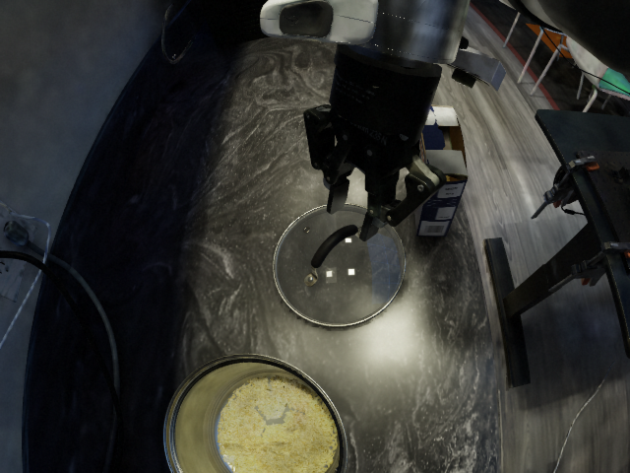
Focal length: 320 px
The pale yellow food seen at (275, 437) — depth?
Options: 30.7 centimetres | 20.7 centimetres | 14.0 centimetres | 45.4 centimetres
30.7 centimetres
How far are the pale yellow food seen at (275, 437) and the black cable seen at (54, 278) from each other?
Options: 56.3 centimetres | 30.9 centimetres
30.9 centimetres
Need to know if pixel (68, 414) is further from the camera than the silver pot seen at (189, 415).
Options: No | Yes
Yes
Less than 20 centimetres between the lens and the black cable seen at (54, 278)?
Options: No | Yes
No
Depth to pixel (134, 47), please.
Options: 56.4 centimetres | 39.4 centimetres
56.4 centimetres
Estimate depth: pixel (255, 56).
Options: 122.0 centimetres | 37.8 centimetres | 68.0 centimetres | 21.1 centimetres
68.0 centimetres
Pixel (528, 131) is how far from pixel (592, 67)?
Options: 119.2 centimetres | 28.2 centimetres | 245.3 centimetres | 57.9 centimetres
57.9 centimetres
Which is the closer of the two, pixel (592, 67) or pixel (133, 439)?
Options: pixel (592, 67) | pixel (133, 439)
pixel (133, 439)
